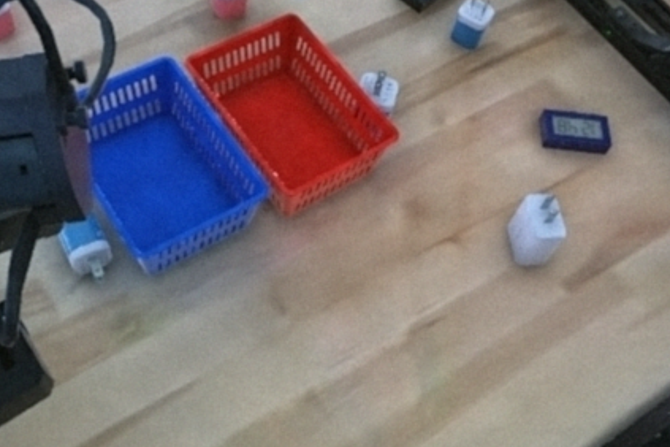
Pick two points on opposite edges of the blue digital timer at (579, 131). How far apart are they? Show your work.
Actual size ~ 6.2 cm
Opposite edges: (540, 127), (611, 135)
Apparent size = sqrt((611 - 540)**2 + (135 - 127)**2) = 71 px
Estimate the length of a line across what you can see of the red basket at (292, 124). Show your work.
Actual size ~ 15.3 cm
Opposite edges: (245, 31), (348, 185)
Apparent size = sqrt((348 - 245)**2 + (185 - 31)**2) = 185 px
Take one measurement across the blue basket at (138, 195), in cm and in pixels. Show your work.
Actual size ~ 11.1 cm
Opposite edges: (99, 204), (221, 123)
Apparent size = sqrt((221 - 99)**2 + (204 - 123)**2) = 146 px
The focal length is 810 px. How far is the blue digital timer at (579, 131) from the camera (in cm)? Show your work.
Depth = focal length * actual size / apparent size = 810 * 6.2 / 71 = 70.7 cm
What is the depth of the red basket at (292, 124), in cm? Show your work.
Depth = focal length * actual size / apparent size = 810 * 15.3 / 185 = 67.0 cm
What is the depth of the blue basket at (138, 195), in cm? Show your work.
Depth = focal length * actual size / apparent size = 810 * 11.1 / 146 = 61.6 cm
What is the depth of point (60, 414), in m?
0.546
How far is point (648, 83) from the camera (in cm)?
76.5
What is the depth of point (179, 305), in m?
0.596
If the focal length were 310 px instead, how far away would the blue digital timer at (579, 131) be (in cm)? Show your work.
Depth = focal length * actual size / apparent size = 310 * 6.2 / 71 = 27.1 cm
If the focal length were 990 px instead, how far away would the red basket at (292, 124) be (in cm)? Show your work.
Depth = focal length * actual size / apparent size = 990 * 15.3 / 185 = 81.9 cm
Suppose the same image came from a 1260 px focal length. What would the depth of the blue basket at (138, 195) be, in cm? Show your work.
Depth = focal length * actual size / apparent size = 1260 * 11.1 / 146 = 95.8 cm
